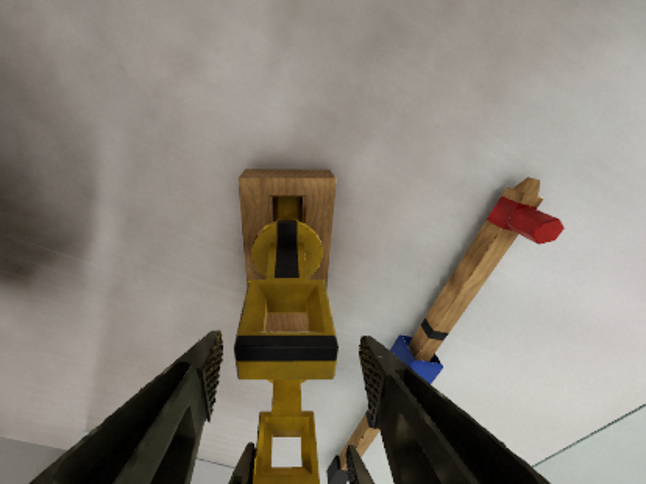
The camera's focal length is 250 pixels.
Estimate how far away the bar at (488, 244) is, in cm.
20.6
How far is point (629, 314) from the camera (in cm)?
24.9
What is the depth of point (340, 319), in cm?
24.9
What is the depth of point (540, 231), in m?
0.156
